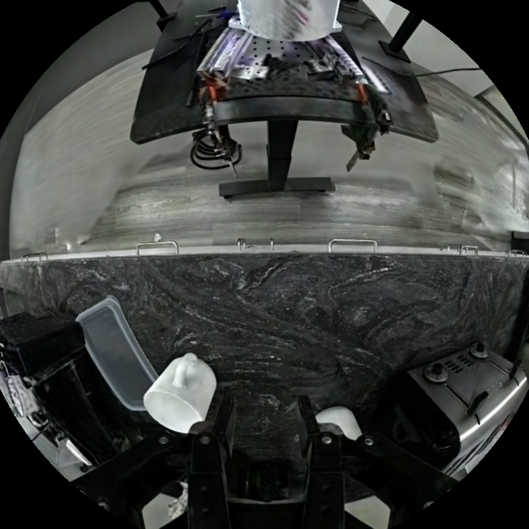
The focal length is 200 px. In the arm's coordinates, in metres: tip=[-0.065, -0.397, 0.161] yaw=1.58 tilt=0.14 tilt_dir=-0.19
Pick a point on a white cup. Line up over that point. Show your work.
White cup: pixel (193, 379)
Where the gripper would land: (268, 321)
Gap right in the picture ≈ -0.090 m
Gap up in the picture ≈ -0.064 m
Picture right, in the arm's axes = (cos(yaw), sin(yaw)) = (cos(1.58), sin(1.58)) = (-0.009, 1.000)
Picture up, in the arm's axes = (-sin(yaw), cos(yaw)) = (-1.000, -0.009)
Move = gap right · picture right + gap up · picture up = -0.090 · (-0.009, 1.000) + (-0.064) · (-1.000, -0.009) = (0.065, -0.089) m
Target = tip + move = (-0.065, -0.397) + (0.065, -0.089) = (0.000, -0.486) m
Length of the move = √(0.065² + (-0.089)²) = 0.110 m
Lined up already (within 0.02 m)? 0.110 ≥ 0.02, so no
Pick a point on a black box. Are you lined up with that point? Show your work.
Black box: pixel (55, 335)
Where the gripper would land: (268, 321)
Gap right in the picture ≈ -0.348 m
Gap up in the picture ≈ -0.038 m
Picture right, in the arm's axes = (cos(yaw), sin(yaw)) = (cos(1.58), sin(1.58)) = (-0.009, 1.000)
Picture up, in the arm's axes = (-sin(yaw), cos(yaw)) = (-1.000, -0.009)
Move = gap right · picture right + gap up · picture up = -0.348 · (-0.009, 1.000) + (-0.038) · (-1.000, -0.009) = (0.041, -0.348) m
Target = tip + move = (-0.065, -0.397) + (0.041, -0.348) = (-0.024, -0.745) m
Length of the move = √(0.041² + (-0.348)²) = 0.350 m
Lined up (within 0.02 m)? 0.350 ≥ 0.02, so no
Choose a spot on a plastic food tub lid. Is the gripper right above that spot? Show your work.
Plastic food tub lid: pixel (107, 339)
Where the gripper would land: (268, 321)
Gap right in the picture ≈ -0.279 m
Gap up in the picture ≈ -0.059 m
Picture right, in the arm's axes = (cos(yaw), sin(yaw)) = (cos(1.58), sin(1.58)) = (-0.009, 1.000)
Picture up, in the arm's axes = (-sin(yaw), cos(yaw)) = (-1.000, -0.009)
Move = gap right · picture right + gap up · picture up = -0.279 · (-0.009, 1.000) + (-0.059) · (-1.000, -0.009) = (0.062, -0.278) m
Target = tip + move = (-0.065, -0.397) + (0.062, -0.278) = (-0.003, -0.675) m
Length of the move = √(0.062² + (-0.278)²) = 0.285 m
Lined up (within 0.02 m)? 0.285 ≥ 0.02, so no
